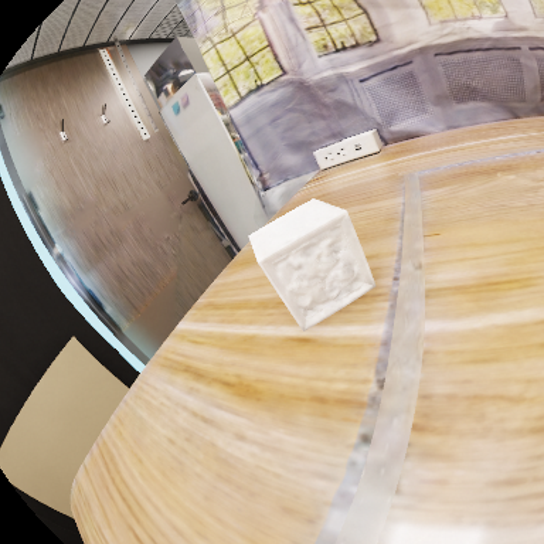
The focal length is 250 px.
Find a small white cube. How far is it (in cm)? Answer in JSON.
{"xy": [309, 271], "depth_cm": 13.3}
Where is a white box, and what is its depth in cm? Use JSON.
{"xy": [327, 155], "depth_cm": 50.0}
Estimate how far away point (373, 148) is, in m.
0.455
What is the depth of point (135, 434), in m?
0.124
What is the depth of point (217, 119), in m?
1.250
